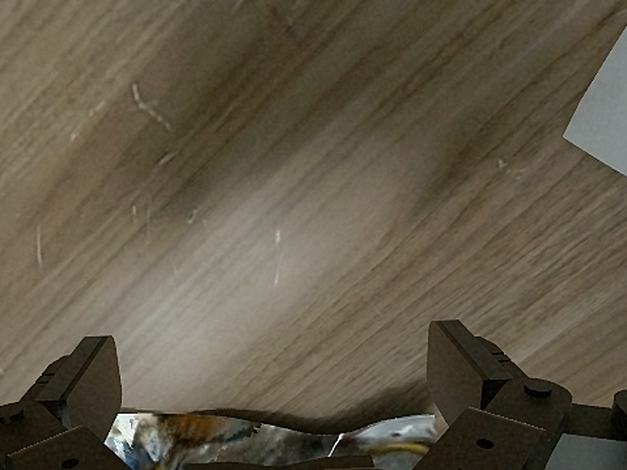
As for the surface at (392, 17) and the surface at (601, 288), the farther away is the surface at (601, 288).
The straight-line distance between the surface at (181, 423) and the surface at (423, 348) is 113 millimetres.
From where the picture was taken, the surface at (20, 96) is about 203 millimetres away.
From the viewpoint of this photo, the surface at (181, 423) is 233 millimetres away.
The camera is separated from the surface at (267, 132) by 215 millimetres.
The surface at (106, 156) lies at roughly 210 millimetres from the camera.
